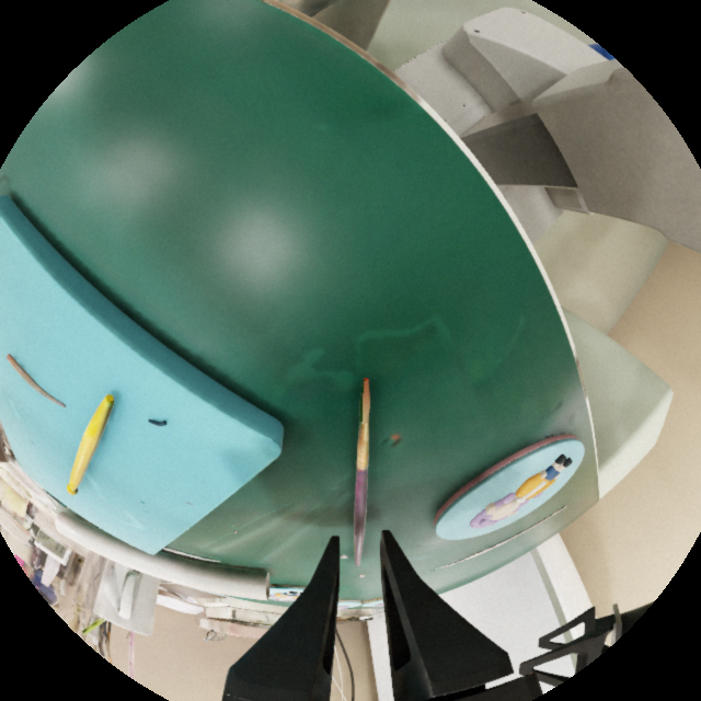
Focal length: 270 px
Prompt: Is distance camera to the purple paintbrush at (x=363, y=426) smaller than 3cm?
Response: No.

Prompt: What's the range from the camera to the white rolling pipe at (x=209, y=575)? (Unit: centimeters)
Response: Somewhere near 13.7cm.

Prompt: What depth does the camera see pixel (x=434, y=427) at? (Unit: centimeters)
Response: Roughly 8.2cm.

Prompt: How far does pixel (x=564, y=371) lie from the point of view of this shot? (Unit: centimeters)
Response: 7.8cm from the camera.

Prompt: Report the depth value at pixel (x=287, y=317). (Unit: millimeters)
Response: The camera is 59mm from pixel (x=287, y=317).

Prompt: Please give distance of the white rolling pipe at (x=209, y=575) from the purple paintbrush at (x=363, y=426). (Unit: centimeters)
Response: Best guess: 19.8cm.

